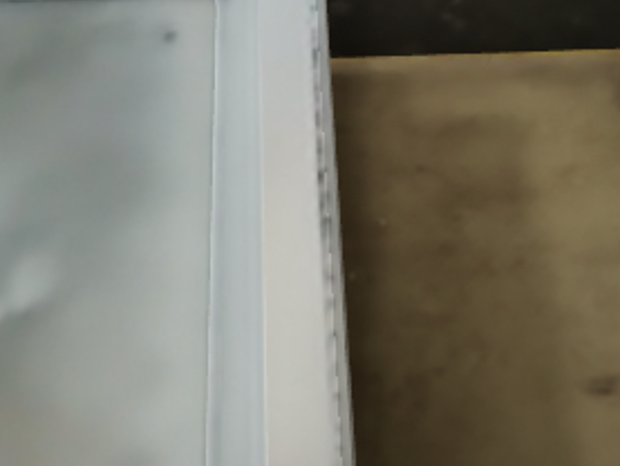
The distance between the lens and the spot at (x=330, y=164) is five inches.
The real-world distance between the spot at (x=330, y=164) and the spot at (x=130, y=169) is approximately two inches.
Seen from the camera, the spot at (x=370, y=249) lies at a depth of seven inches.
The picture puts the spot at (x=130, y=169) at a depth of six inches.
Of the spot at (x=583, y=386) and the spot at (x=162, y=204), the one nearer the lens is the spot at (x=162, y=204).
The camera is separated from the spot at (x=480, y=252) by seven inches.
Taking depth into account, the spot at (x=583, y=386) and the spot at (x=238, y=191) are four inches apart.
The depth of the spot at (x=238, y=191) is five inches.
